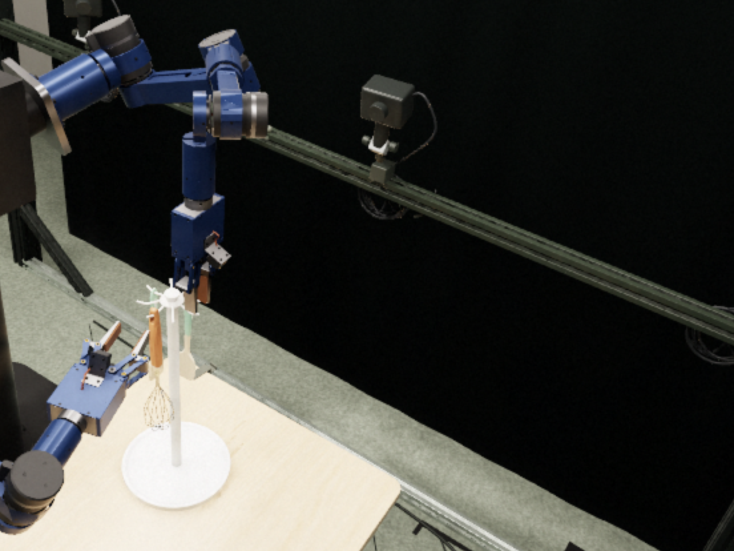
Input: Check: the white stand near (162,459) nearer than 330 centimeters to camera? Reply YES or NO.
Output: YES
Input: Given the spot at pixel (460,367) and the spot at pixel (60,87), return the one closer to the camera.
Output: the spot at pixel (60,87)
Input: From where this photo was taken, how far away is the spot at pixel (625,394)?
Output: ~209 centimeters
